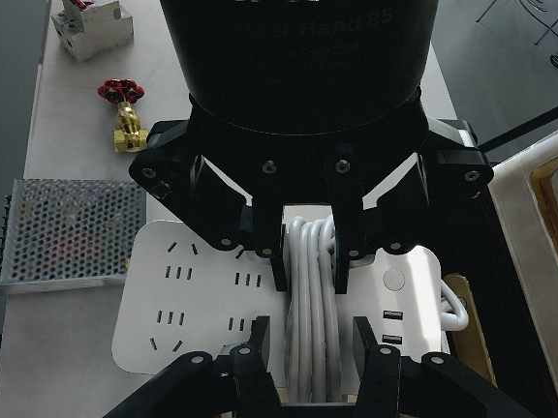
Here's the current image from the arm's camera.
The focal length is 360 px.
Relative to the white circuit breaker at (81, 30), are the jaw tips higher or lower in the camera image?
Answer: Lower.
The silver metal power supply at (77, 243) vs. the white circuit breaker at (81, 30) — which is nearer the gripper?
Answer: The silver metal power supply.
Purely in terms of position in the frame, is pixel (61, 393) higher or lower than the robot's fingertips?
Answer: Lower.
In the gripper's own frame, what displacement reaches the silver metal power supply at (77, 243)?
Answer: 20.1 centimetres to the left, 2.3 centimetres up, 12.2 centimetres forward.
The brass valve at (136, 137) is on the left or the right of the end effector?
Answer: Left.
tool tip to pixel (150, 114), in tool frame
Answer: 18.7 centimetres to the left, 15.2 centimetres up, 25.2 centimetres forward.
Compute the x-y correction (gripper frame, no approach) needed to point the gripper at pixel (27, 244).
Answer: 23.6 centimetres to the left, 2.5 centimetres up.
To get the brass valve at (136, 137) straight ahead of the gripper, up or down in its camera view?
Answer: Up.
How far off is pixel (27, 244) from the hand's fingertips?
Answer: 26.1 centimetres.
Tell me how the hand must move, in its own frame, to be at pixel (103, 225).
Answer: 18.6 centimetres to the left, 3.6 centimetres up, 13.6 centimetres forward.
